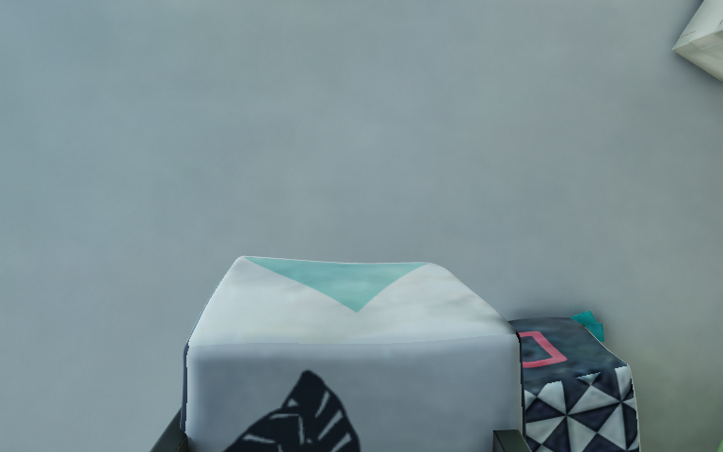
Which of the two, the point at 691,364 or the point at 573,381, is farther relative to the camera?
the point at 691,364

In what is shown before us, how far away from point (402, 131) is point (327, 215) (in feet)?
0.219

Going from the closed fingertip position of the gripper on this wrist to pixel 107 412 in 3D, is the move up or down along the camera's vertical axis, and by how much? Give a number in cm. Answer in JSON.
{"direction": "down", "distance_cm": 6.7}

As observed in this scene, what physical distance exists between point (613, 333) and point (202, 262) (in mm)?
253

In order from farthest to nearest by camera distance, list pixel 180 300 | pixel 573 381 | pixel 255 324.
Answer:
pixel 180 300
pixel 573 381
pixel 255 324

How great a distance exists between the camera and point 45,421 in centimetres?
33.5

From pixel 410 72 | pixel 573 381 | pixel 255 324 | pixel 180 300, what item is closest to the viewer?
pixel 255 324

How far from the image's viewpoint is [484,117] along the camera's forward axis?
0.304m

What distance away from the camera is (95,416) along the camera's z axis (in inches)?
13.13

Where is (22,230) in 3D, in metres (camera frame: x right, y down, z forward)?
(-0.208, 0.003, 0.321)

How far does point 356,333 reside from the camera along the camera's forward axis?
120 mm

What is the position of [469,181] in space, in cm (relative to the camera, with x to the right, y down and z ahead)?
(6.4, -2.6, 30.9)

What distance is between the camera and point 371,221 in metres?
0.313

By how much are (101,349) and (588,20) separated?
0.352 metres

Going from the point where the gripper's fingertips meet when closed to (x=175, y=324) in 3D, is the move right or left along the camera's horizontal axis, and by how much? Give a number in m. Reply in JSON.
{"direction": "left", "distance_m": 0.111}

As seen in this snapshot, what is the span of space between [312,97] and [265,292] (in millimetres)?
189

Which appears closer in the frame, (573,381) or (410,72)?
(573,381)

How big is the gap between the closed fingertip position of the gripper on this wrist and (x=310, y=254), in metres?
0.171

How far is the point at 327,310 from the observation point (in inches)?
5.15

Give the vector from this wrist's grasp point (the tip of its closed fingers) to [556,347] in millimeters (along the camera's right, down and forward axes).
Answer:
(103, 9, 111)

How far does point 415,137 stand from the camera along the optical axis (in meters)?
0.307

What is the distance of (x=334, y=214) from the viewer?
31.3 cm

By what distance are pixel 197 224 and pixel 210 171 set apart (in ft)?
0.108

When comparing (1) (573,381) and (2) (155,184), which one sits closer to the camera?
(1) (573,381)

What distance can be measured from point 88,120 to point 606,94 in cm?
30.4

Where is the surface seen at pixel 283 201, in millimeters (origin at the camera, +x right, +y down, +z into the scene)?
(-47, -14, 314)

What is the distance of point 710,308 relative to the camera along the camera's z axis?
313 millimetres
